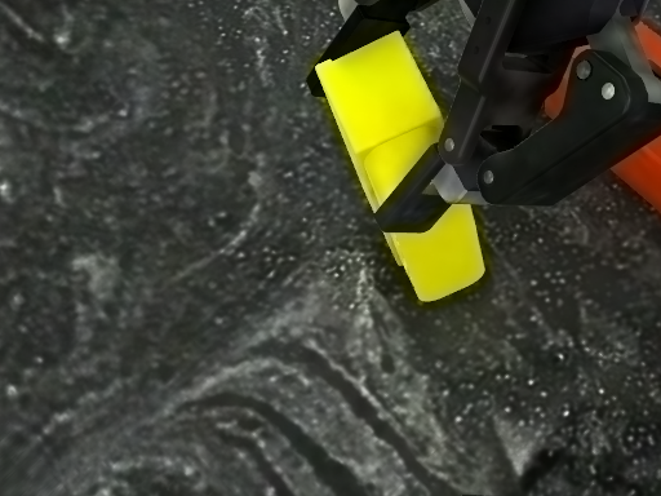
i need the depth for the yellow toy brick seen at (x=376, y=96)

38.7 centimeters

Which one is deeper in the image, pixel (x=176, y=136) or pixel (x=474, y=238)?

pixel (x=176, y=136)

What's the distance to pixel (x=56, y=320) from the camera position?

49.2 centimeters

